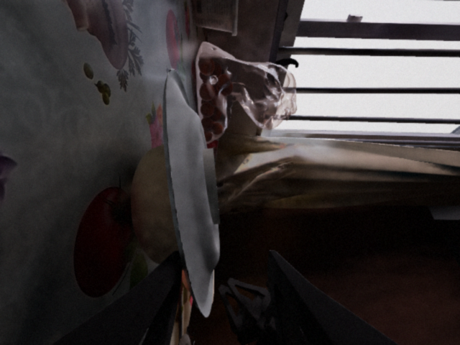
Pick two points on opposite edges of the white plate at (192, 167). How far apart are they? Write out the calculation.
Physical span ≈ 18.4 cm
Edge pixels: (182, 82), (204, 317)
Span in the image = √((204 − 182)² + (317 − 82)²) = 236 px
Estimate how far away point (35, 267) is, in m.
0.09
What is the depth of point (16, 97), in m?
0.08
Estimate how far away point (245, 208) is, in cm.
86.7
